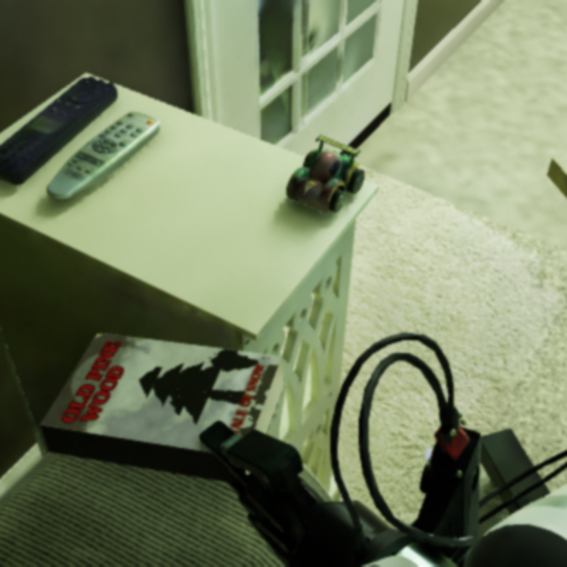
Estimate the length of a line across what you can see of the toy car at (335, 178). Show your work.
Actual size ≈ 6.7 cm
Edges: (303, 165), (360, 188)
Size in the image = √((360 − 303)² + (188 − 165)²) = 61 px
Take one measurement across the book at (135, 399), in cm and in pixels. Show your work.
Actual size ≈ 17.4 cm
Edges: (63, 387), (270, 422)
Size in the image = √((270 − 63)² + (422 − 387)²) = 210 px
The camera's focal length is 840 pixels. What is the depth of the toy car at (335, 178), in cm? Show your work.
Depth = focal length × actual size ÷ size in the image = 840 × 6.7 ÷ 61 = 92.3 cm
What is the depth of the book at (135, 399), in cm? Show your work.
Depth = focal length × actual size ÷ size in the image = 840 × 17.4 ÷ 210 = 69.6 cm
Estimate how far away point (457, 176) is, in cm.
214.9
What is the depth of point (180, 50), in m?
1.38
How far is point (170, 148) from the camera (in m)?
0.98
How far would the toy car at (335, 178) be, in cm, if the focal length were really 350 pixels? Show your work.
Depth = focal length × actual size ÷ size in the image = 350 × 6.7 ÷ 61 = 38.4 cm
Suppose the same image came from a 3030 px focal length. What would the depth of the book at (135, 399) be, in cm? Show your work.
Depth = focal length × actual size ÷ size in the image = 3030 × 17.4 ÷ 210 = 251.1 cm
